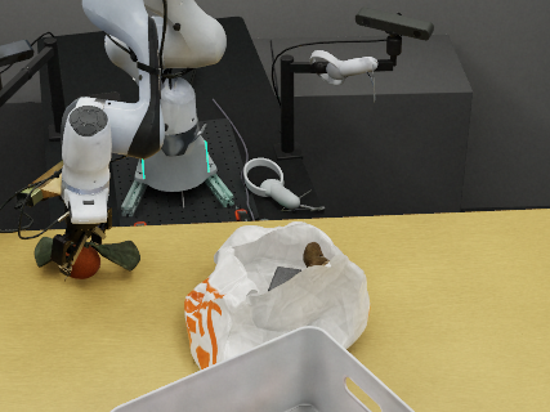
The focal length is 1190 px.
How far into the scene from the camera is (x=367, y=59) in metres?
2.584

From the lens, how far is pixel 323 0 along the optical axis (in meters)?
3.895

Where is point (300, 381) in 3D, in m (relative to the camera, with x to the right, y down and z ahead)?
(0.043, 0.293, 1.982)

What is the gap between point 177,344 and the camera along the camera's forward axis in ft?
7.060

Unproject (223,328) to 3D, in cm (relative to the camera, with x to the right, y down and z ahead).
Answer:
(-8.9, 21.2, 204.4)

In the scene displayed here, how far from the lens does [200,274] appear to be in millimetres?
2329

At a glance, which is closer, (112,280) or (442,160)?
(112,280)

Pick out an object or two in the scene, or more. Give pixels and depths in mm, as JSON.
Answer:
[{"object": "controller", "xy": [281, 197], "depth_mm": 2659}]

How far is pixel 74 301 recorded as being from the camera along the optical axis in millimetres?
2261

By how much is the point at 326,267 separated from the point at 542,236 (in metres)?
0.612

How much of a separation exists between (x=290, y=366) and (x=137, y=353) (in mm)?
328

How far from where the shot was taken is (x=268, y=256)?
7.590ft

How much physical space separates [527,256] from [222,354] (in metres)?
0.704

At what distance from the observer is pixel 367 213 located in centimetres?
385.2

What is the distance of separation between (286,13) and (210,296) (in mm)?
1974

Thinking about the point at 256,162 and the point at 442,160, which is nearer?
the point at 256,162

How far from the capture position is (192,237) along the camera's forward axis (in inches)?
95.94

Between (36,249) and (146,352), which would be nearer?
(146,352)
